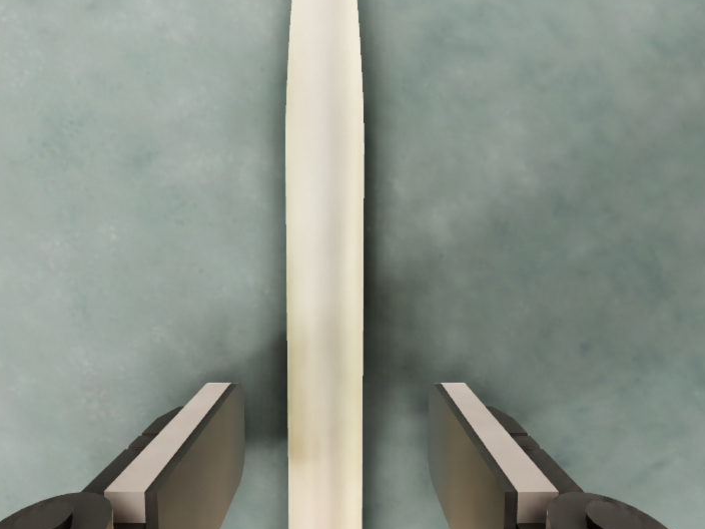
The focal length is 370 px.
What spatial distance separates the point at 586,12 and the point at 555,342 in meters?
0.075

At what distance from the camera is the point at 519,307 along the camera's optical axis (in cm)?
8.9

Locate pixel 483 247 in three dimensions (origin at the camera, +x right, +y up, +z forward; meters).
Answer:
(0.030, 0.004, 0.088)

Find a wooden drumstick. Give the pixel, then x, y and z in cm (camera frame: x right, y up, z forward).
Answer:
[317,377], at (-0.7, -2.2, 7.3)

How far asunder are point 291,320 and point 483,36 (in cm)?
7.6

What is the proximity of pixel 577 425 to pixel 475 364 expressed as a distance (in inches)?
1.15

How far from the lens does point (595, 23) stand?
3.34 inches

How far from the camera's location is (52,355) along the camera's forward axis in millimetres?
87

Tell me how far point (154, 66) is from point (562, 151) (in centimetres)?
9.5

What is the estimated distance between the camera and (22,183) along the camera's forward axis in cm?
8.4

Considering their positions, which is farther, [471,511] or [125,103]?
[125,103]

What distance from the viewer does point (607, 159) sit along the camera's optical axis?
0.087 meters

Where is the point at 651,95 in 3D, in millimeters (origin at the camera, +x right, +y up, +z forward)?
(68, 38, 86)

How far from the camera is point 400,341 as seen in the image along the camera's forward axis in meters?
0.089

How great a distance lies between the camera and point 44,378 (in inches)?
3.44

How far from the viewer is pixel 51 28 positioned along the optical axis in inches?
3.20

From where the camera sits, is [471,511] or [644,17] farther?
[644,17]
